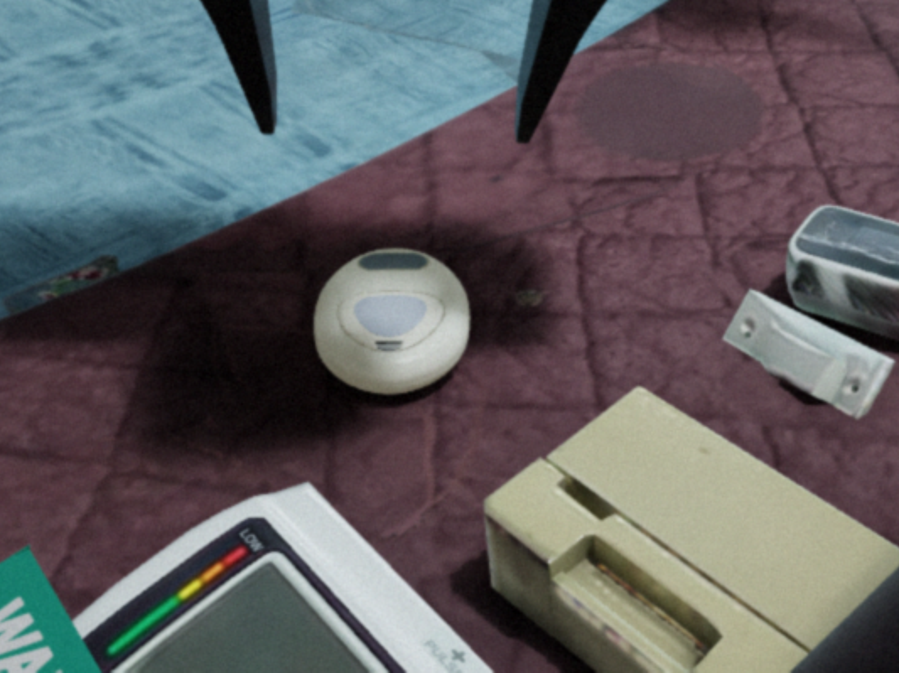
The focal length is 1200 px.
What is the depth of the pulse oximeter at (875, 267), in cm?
41.1
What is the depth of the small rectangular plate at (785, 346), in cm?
42.2
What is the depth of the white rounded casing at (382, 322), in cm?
40.8
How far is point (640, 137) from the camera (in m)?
0.536
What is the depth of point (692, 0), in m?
0.628
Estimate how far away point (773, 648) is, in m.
0.277
